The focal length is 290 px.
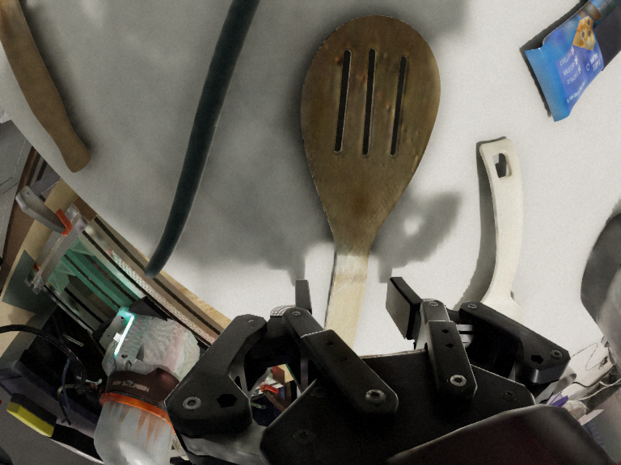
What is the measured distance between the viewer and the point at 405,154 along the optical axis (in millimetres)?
129

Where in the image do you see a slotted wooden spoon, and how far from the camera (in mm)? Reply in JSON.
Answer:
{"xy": [363, 207], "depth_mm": 142}

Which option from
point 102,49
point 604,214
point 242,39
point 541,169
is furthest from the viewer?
point 604,214

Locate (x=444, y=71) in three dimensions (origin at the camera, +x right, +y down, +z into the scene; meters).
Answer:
(0.065, -0.079, 0.114)

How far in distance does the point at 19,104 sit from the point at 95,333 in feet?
1.576

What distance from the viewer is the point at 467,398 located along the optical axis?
61 millimetres

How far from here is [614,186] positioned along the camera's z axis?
0.155 meters

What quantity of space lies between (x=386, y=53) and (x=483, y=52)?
5.9cm

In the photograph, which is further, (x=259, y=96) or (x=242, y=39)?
(x=259, y=96)

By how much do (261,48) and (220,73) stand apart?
0.047 meters

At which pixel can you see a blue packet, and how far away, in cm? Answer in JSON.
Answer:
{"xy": [585, 59], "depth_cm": 9.2}

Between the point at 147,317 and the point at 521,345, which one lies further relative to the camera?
the point at 147,317

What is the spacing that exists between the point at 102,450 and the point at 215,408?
1.182 ft

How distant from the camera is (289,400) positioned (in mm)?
573

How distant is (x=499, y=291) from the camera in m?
0.173

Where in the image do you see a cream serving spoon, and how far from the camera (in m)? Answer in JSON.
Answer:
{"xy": [506, 211], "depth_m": 0.137}

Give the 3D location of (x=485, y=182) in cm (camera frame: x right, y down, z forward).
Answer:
(10.5, -3.0, 14.8)

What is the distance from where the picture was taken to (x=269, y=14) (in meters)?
0.098

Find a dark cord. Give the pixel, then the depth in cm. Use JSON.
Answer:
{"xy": [204, 129], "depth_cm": 8.4}

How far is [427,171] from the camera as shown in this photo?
5.64 inches

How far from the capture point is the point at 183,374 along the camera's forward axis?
37.4cm
